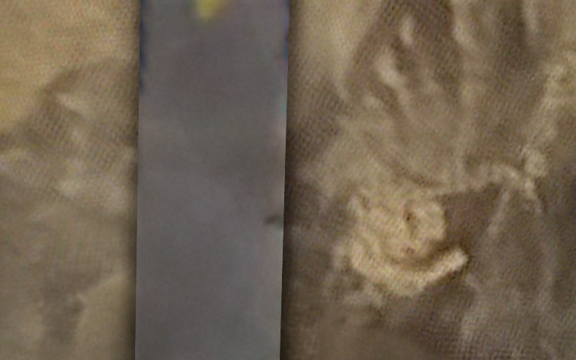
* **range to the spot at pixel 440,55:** 14.8 cm
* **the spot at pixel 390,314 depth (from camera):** 15.2 cm
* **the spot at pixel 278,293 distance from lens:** 14.4 cm
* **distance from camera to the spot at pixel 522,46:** 14.9 cm
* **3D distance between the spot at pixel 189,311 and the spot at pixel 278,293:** 2.3 cm
